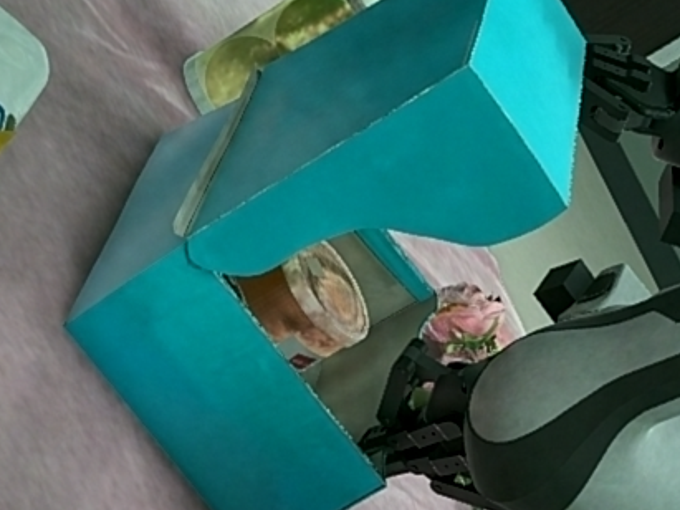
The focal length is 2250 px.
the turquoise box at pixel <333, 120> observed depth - 4.3 feet
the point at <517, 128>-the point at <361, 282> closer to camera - the point at <517, 128>
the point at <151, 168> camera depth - 5.0 feet
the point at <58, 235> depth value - 4.5 feet
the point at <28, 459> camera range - 4.0 feet
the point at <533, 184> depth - 4.1 feet
